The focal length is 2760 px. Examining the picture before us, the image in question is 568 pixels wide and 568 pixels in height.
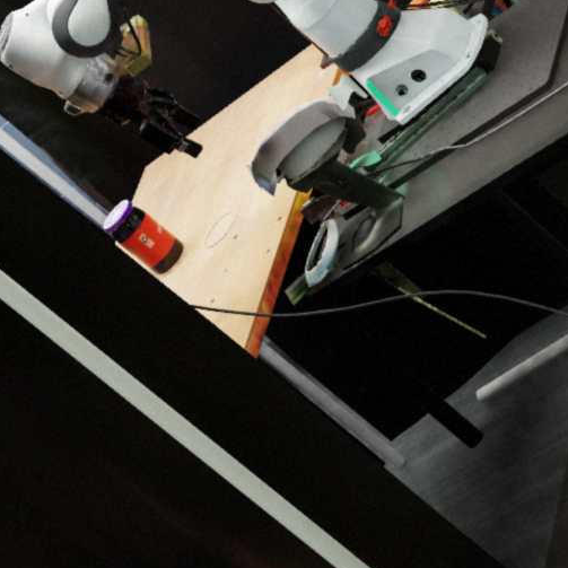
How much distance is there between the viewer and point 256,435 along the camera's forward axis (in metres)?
3.914

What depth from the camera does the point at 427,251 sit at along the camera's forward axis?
5377 millimetres

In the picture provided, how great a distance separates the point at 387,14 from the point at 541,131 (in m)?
0.391

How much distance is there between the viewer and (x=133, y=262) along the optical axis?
12.399 ft

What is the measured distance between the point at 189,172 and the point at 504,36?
3.060 feet

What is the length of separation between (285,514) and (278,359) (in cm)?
169.0

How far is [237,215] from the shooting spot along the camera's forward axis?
184.50 inches

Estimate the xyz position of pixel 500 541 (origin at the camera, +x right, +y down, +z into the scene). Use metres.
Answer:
(0.404, 0.480, 5.131)

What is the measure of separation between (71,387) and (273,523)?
1.195 ft

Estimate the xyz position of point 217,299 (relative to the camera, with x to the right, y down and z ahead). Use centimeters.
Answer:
(-10.9, 2.6, 449.5)

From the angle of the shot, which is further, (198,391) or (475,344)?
(475,344)

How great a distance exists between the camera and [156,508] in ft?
13.209

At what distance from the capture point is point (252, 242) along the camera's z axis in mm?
4545

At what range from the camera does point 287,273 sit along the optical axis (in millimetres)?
5277

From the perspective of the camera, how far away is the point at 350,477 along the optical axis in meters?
3.950

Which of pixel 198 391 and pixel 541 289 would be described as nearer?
pixel 198 391
